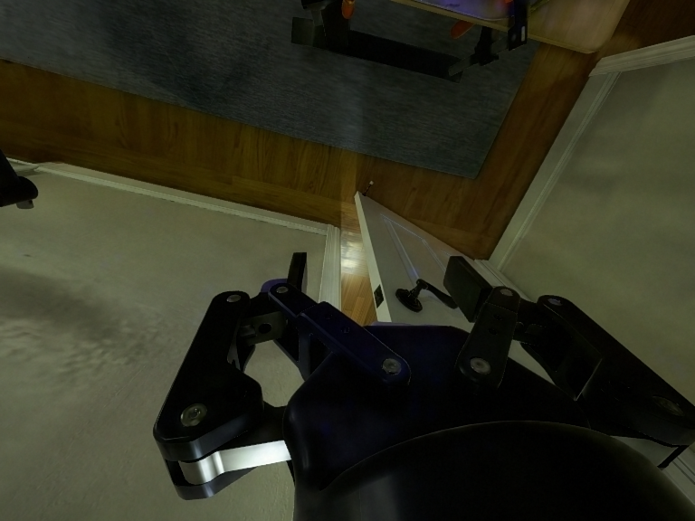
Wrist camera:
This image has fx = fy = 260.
Question: Compute the depth of the surface at [70, 387] in camera coordinates. I need it in mm.
Answer: 449 mm

Question: Looking at this photo, what's the depth of the surface at [479, 127] (mm)?
Answer: 1219 mm

Question: Is it the surface at [395, 176] or the surface at [371, 292] that's closer to the camera?
Answer: The surface at [395, 176]

Question: Is the surface at [220, 302] or the surface at [689, 41] the nearer one?
Answer: The surface at [220, 302]

Question: If I'm looking through this camera, how far away is the surface at [489, 329] (mm)?
Answer: 89 mm

